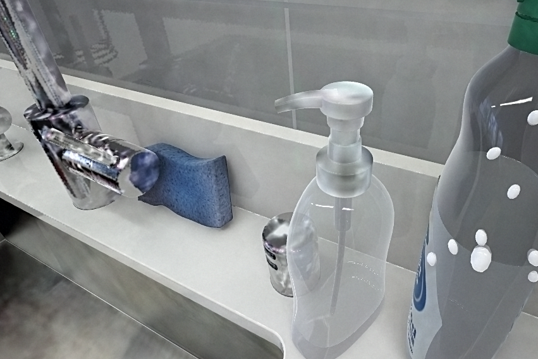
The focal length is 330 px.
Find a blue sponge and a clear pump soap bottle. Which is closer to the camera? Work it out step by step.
Blue sponge: pixel (186, 194), depth ≈ 32.9 cm
Clear pump soap bottle: pixel (324, 268), depth ≈ 17.0 cm
Depths: 17.0 < 32.9
Closer to the camera: clear pump soap bottle
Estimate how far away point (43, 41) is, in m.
0.283
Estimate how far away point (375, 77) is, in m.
0.224
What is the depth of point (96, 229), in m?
0.332
